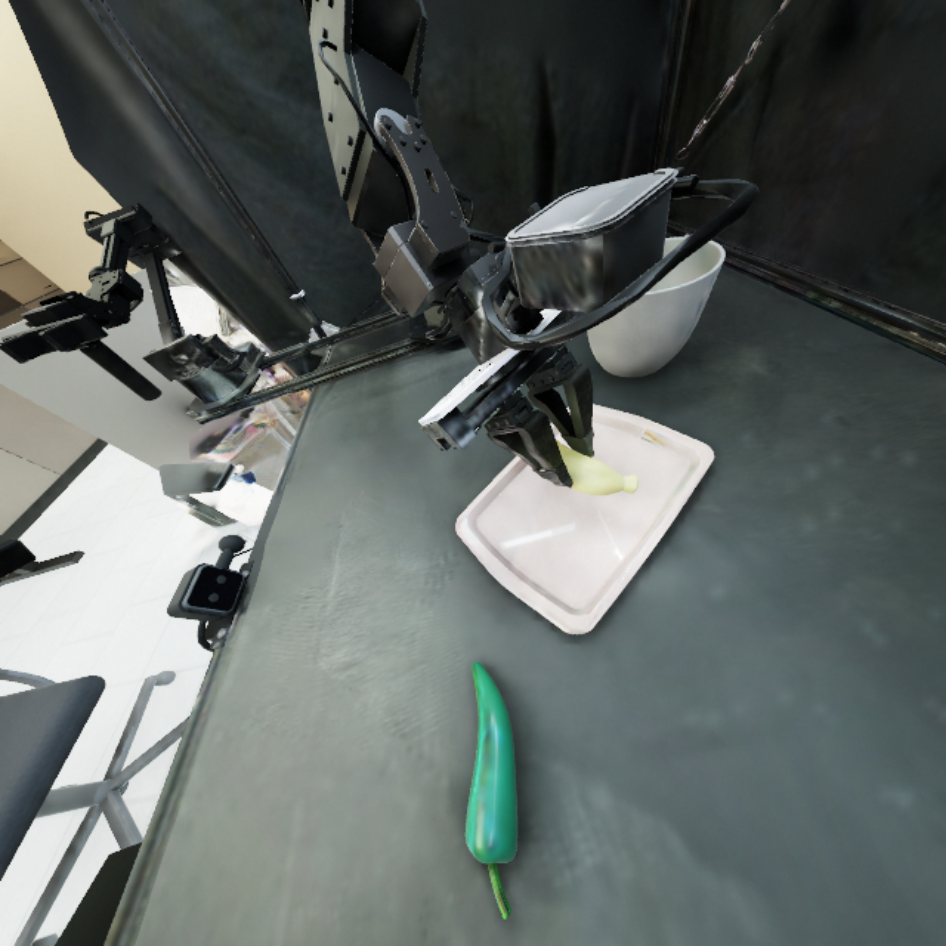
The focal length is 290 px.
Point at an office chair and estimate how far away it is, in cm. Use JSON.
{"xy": [58, 713], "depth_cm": 66.5}
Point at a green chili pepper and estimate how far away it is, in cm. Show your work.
Position in the image: (494, 788)
Endpoints: (470, 790), (515, 790)
Size in the image = 515 - 470 = 45 px
True size ≈ 2.6 cm
Depth = focal length × true size / size in the image = 290 × 2.6 / 45 = 16.8 cm
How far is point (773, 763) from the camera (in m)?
0.160
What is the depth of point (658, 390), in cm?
34.0
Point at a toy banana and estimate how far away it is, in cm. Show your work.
Position in the image: (600, 475)
Endpoints: (583, 493), (598, 460)
Size in the image = √((598 - 583)² + (493 - 460)²) = 36 px
True size ≈ 2.9 cm
Depth = focal length × true size / size in the image = 290 × 2.9 / 36 = 23.4 cm
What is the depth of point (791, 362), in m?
0.315
